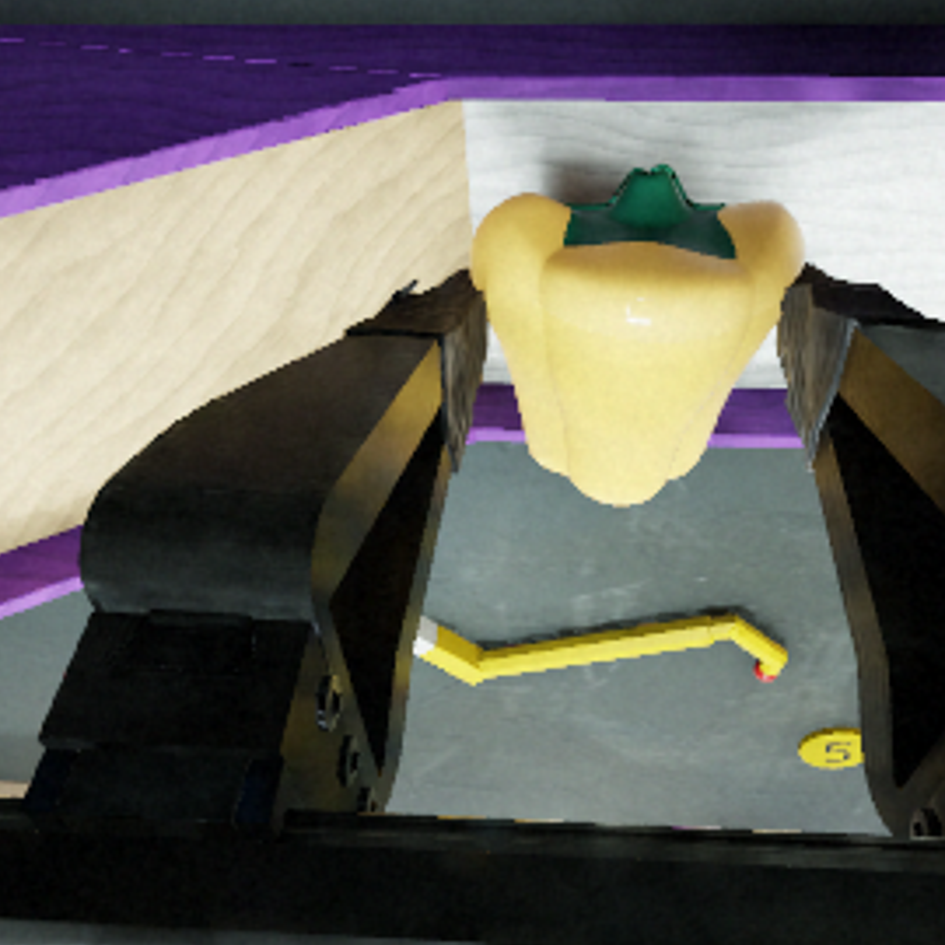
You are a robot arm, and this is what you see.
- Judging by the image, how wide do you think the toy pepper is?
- 4.5 centimeters.
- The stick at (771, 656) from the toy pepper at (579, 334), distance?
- 16.5 centimeters.
